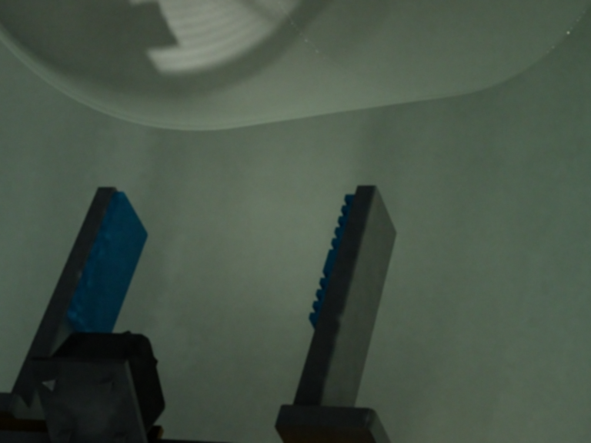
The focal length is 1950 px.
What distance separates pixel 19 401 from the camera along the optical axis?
0.537m

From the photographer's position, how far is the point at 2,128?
0.817 meters

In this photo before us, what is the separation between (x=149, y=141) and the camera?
2.594 feet

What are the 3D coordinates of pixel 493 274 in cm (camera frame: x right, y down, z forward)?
(7.5, 2.0, 74.0)

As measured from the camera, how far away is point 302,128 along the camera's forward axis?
764mm

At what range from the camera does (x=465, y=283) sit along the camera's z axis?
2.443 ft

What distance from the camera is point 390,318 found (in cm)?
75.8

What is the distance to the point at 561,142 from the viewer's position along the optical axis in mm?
724

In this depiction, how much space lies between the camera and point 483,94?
734 millimetres

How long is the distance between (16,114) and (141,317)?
10.0 cm

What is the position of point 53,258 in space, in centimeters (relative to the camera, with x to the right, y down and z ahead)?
(-10.1, 1.5, 81.4)

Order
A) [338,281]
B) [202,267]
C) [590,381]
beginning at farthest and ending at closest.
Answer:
[202,267] > [590,381] > [338,281]

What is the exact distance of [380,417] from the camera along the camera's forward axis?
2.507ft

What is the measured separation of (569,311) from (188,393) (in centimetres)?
16.4

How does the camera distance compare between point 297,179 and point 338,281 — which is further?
point 297,179

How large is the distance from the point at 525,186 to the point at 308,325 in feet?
0.346

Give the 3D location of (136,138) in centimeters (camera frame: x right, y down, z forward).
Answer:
(-6.5, -3.4, 79.3)

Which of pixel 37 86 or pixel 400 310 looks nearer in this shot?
pixel 400 310

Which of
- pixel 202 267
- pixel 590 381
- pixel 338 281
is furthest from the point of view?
pixel 202 267

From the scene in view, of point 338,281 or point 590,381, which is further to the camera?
point 590,381

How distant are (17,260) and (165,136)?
0.290ft

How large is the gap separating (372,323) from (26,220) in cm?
29.9

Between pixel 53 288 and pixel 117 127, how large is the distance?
0.245 ft
